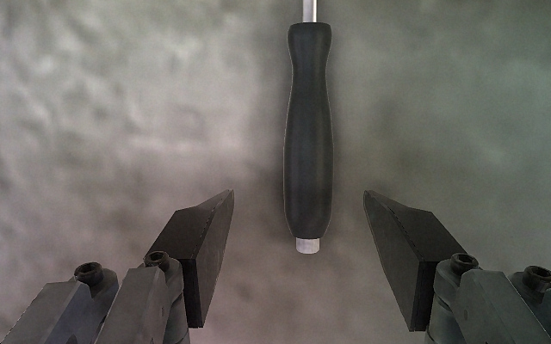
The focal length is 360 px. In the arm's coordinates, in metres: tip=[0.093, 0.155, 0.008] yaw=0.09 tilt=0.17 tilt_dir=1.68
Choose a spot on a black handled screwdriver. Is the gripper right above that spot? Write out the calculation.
Black handled screwdriver: pixel (309, 50)
Where the gripper would land: (298, 192)
Error right in the picture ≈ 0.004 m
Error up in the picture ≈ 0.057 m
Picture right, in the arm's axes = (cos(yaw), sin(yaw)) = (cos(0.09), sin(0.09)) = (0.996, 0.090)
Picture up, in the arm's axes = (-sin(yaw), cos(yaw)) = (-0.090, 0.996)
Move = error right × picture right + error up × picture up = 0.004 × (0.996, 0.090) + 0.057 × (-0.090, 0.996) = (-0.001, 0.057) m
Target = tip + move = (0.093, 0.155) + (-0.001, 0.057) = (0.092, 0.212) m
Length of the move = √((-0.001)² + 0.057²) = 0.057 m
Lined up (within 0.02 m)? 0.057 ≥ 0.02, so no
